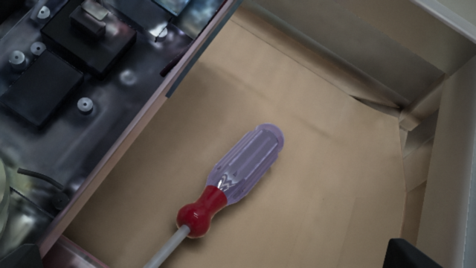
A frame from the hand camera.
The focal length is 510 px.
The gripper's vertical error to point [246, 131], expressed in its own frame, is 3.7 in down.
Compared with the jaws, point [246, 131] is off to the right.
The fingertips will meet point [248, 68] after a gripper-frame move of 0.8 in to the right, 2.8 in down and 10.2 in forward.
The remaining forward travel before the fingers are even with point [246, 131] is 8.2 in.
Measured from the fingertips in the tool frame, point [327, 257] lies 2.4 in to the right, 5.4 in down and 5.4 in forward.
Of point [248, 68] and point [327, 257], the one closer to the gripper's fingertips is point [327, 257].
